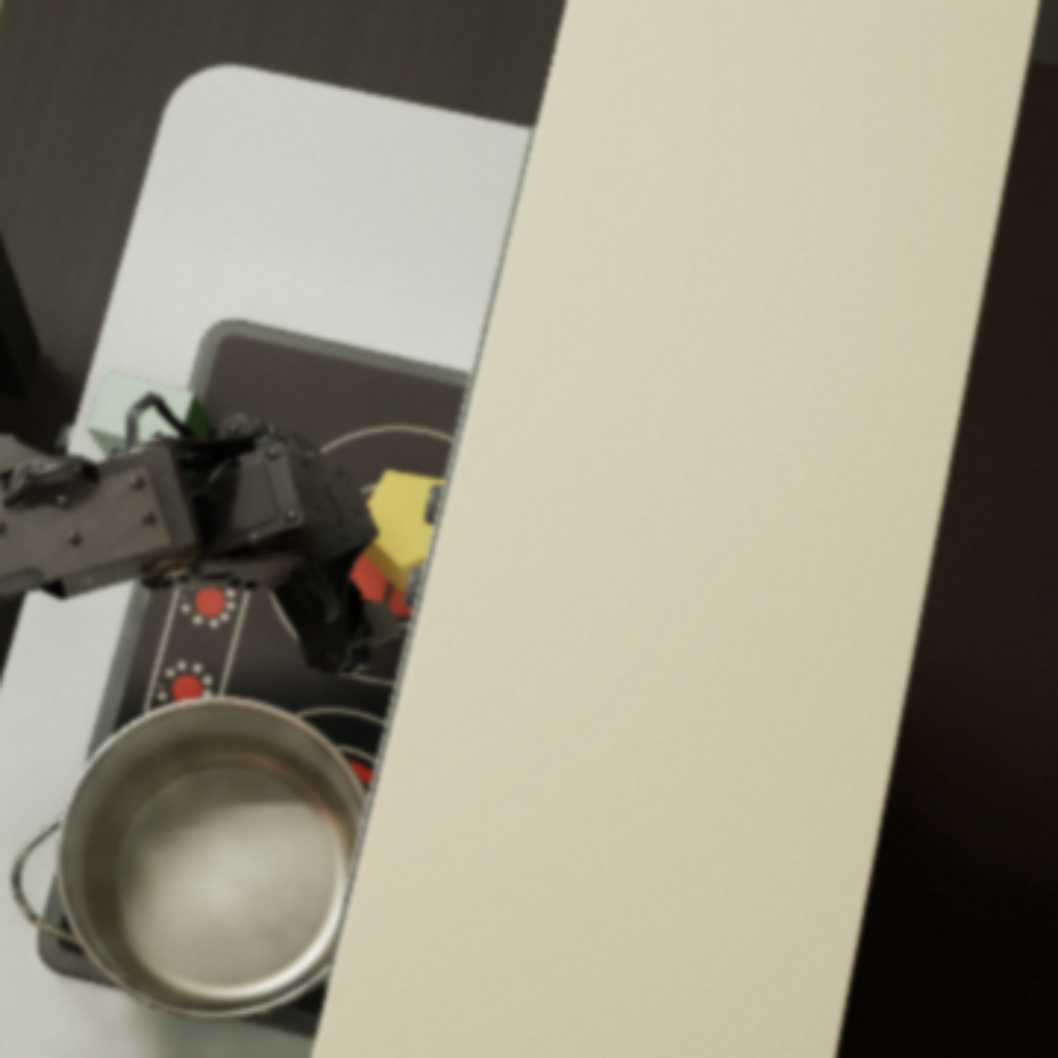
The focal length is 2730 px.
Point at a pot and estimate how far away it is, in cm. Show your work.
Pixel: (265, 830)
Edges: (118, 987), (311, 726)
Size in the image = √((311 − 118)² + (987 − 726)²) = 325 px
Actual size ≈ 12.0 cm
Distance = focal length × actual size ÷ size in the image = 2730 × 12.0 ÷ 325 = 100.8 cm
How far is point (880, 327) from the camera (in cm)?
70.1
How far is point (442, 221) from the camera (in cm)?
113.8
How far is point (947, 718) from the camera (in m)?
1.631
